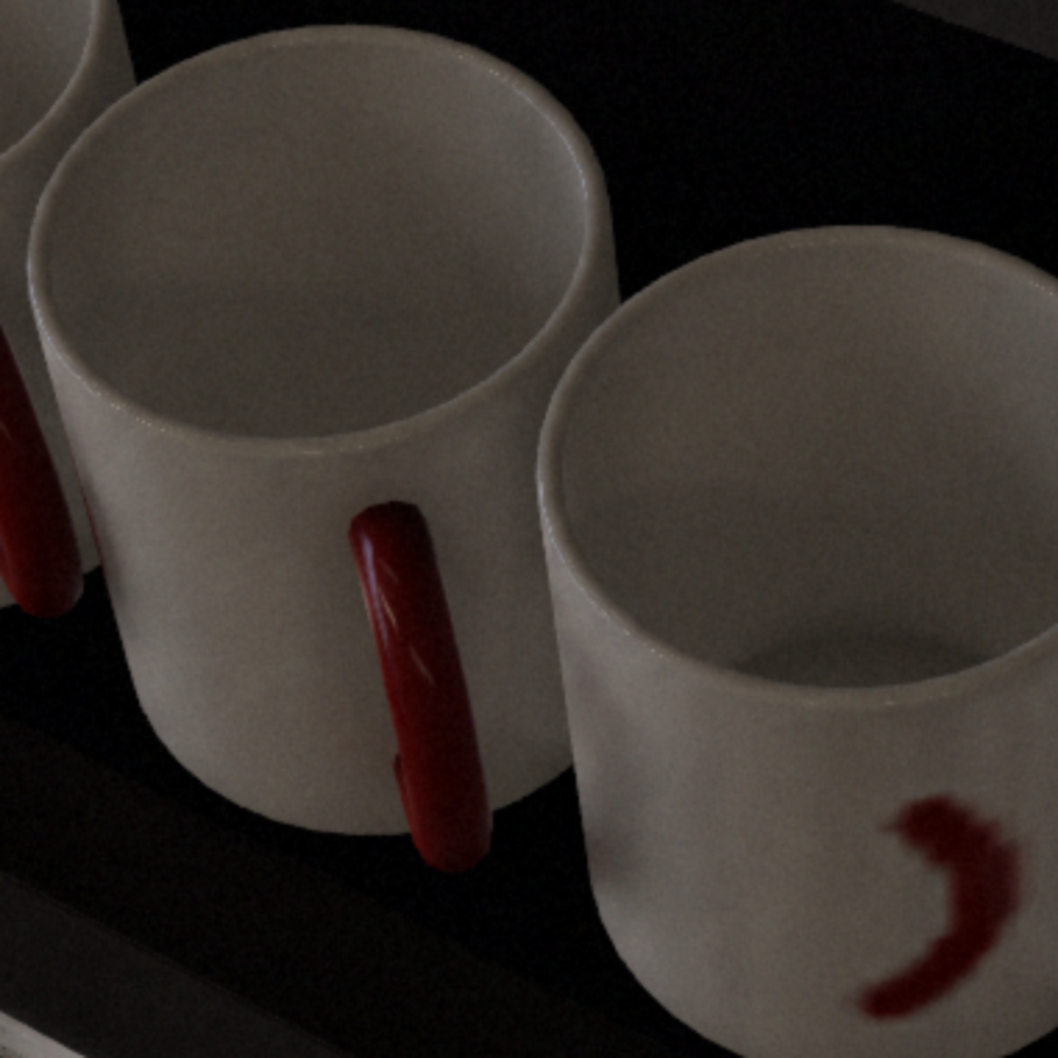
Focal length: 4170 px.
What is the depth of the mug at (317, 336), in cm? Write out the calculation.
Physical size ≈ 11.9 cm
Opposite edges: (267, 818), (350, 25)
Size in pixels = √((350 − 267)² + (818 − 25)²) = 797 px
Depth = focal length × physical size ÷ size in pixels = 4170 × 11.9 ÷ 797 = 62.3 cm
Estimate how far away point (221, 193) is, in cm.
62.7
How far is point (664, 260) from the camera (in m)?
0.700
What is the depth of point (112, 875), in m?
0.635
